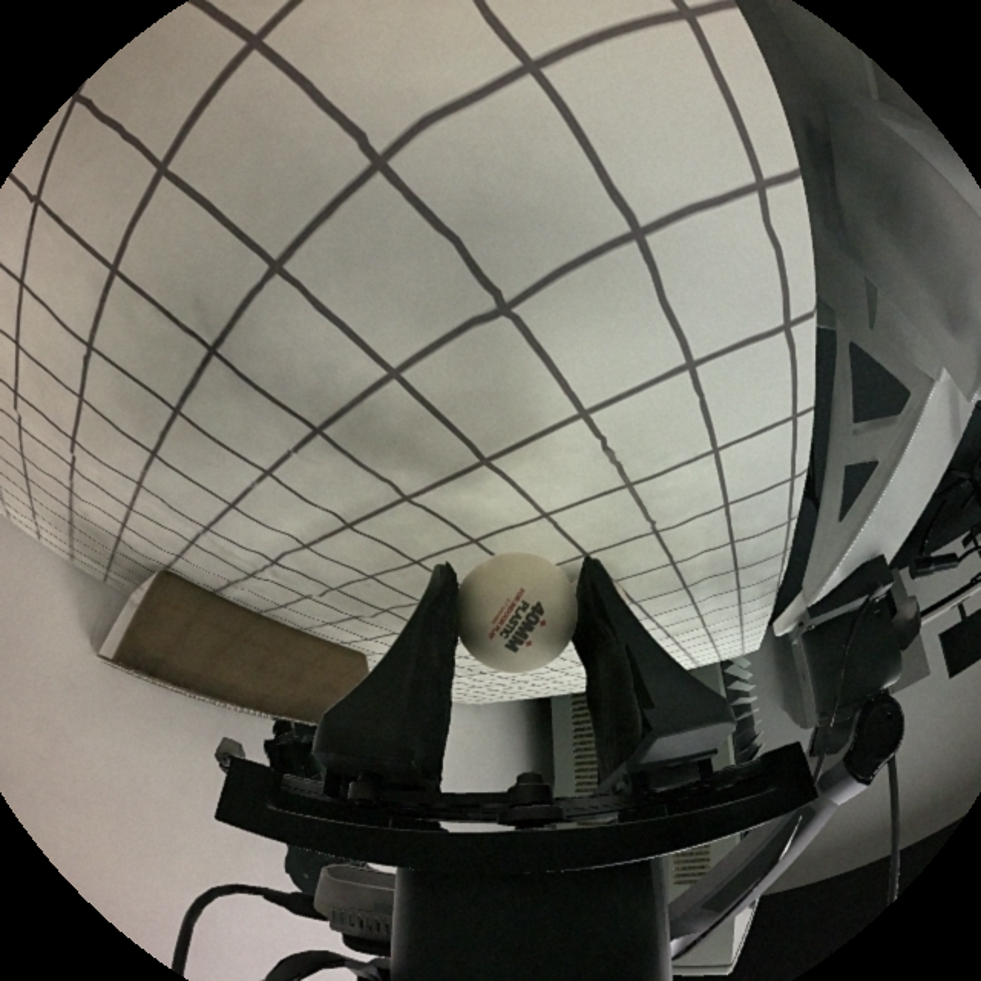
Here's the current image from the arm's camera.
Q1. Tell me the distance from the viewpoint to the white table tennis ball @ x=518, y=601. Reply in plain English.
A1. The photo places the white table tennis ball @ x=518, y=601 at a depth of 10.7 cm.

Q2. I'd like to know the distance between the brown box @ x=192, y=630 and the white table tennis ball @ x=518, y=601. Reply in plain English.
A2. The Euclidean distance from the brown box @ x=192, y=630 to the white table tennis ball @ x=518, y=601 measures 28.1 cm.

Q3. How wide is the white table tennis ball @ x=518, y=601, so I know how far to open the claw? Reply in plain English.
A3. The estimated width of the white table tennis ball @ x=518, y=601 is 3.7 cm.

